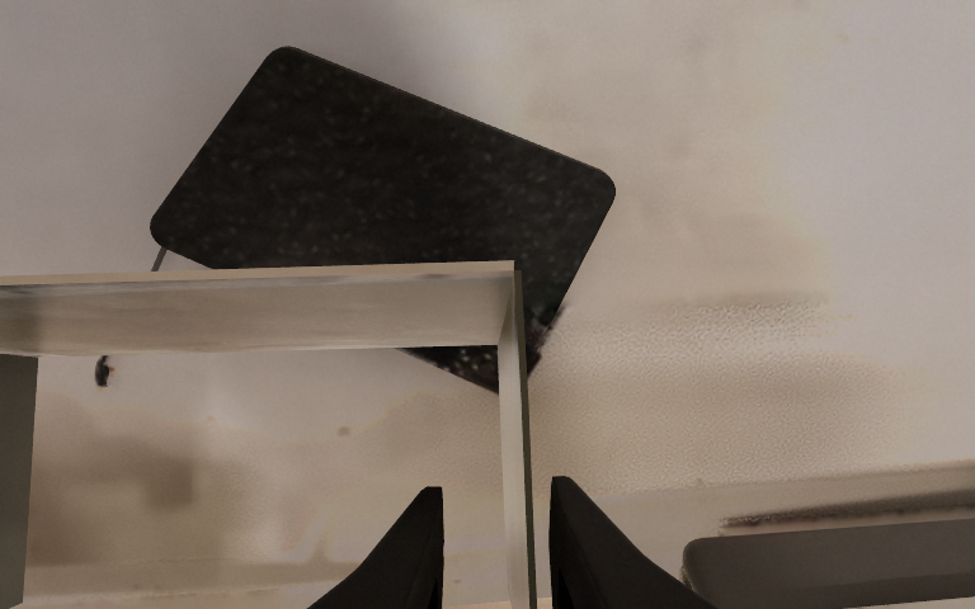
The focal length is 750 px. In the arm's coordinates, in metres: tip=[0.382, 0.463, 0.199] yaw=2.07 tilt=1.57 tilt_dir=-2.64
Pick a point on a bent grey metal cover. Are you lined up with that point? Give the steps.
Bent grey metal cover: at (211, 314)
Where the gripper would land if lowered vertically: below the image
Error right in the image ≈ -0.054 m
Error up in the image ≈ 0.032 m
Image right, in the arm's axes = (cos(yaw), sin(yaw)) = (cos(2.07), sin(2.07)) = (-0.479, 0.878)
Image up, in the arm's axes = (-sin(yaw), cos(yaw)) = (-0.878, -0.479)
Move = error right · image right + error up · image up = -0.054 · (-0.479, 0.878) + 0.032 · (-0.878, -0.479) = (-0.002, -0.063) m
Target = tip + move = (0.382, 0.463) + (-0.002, -0.063) = (0.380, 0.400) m
Length of the move = √((-0.002)² + (-0.063)²) = 0.063 m
Lined up (within 0.02 m)? 0.063 ≥ 0.02, so no
